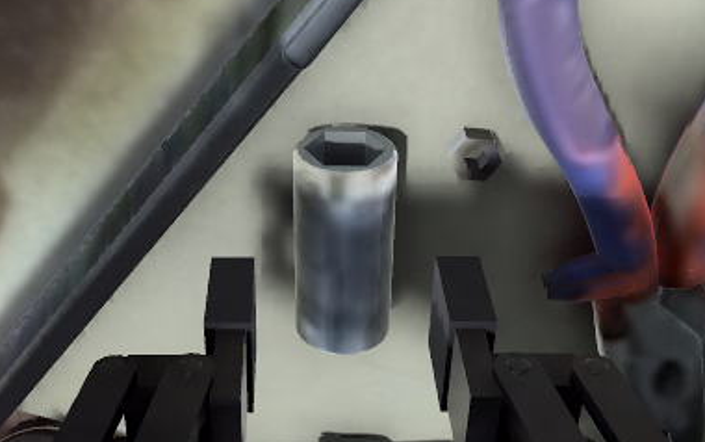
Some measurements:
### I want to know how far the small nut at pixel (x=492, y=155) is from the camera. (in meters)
0.211 m

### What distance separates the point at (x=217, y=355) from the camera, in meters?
0.142 m

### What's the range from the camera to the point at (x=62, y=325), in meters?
0.202 m

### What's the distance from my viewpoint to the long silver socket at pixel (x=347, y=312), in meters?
0.210 m

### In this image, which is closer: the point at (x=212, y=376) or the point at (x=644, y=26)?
the point at (x=212, y=376)

